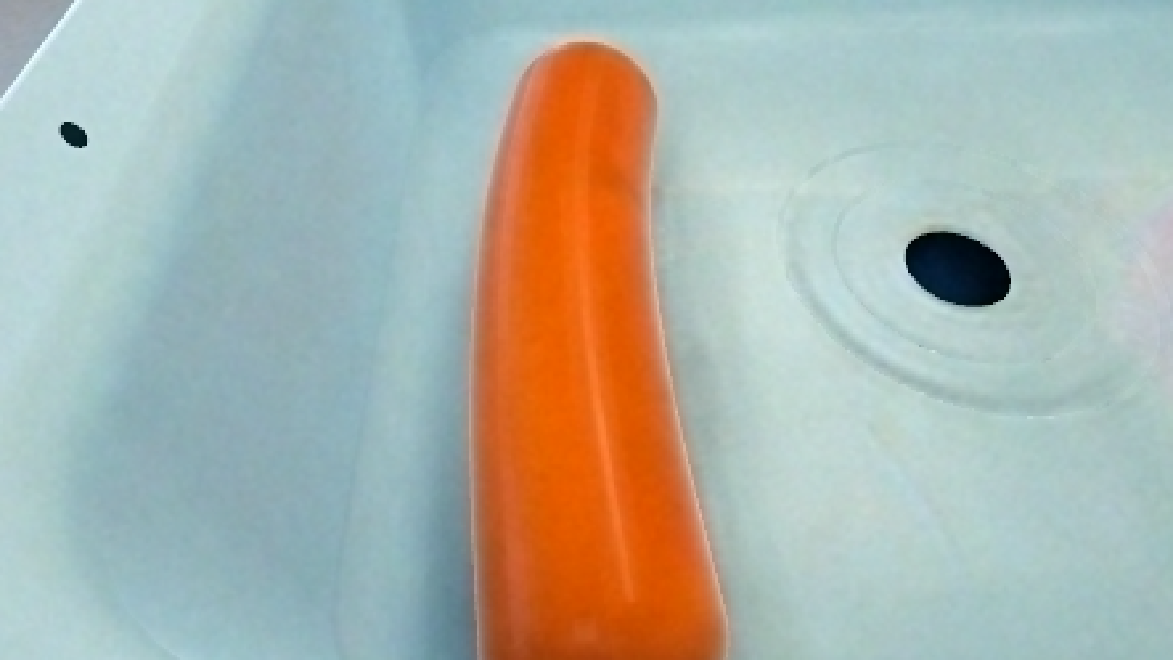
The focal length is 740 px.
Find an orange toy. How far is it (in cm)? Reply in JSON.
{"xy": [591, 589], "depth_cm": 7.2}
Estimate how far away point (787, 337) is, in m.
0.12
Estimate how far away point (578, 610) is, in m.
0.07
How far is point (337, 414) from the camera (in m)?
0.10
